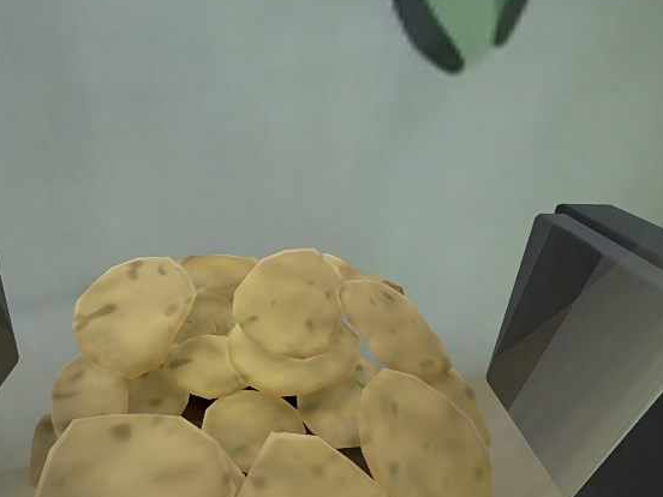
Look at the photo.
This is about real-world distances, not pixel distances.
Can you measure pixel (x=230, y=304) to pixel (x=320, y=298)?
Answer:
2.3 cm
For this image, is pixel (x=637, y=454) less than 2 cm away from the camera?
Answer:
No
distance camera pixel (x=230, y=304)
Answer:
9.7 cm
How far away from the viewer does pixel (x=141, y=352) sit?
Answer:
7.3 cm
